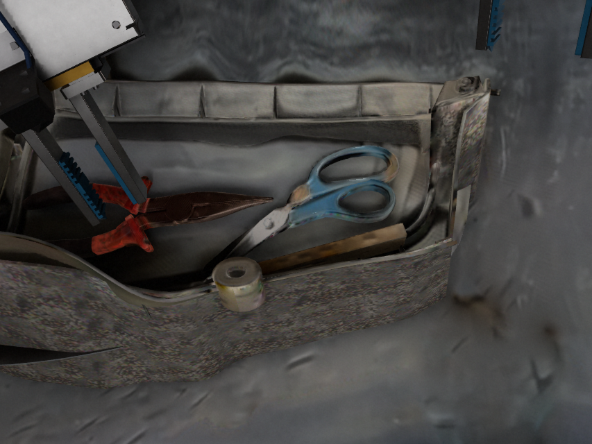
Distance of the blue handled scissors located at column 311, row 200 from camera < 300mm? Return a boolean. False
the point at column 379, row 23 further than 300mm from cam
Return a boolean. True
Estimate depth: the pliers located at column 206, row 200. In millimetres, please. Close to 427mm.
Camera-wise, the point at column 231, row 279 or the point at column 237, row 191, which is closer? I'd say the point at column 231, row 279.
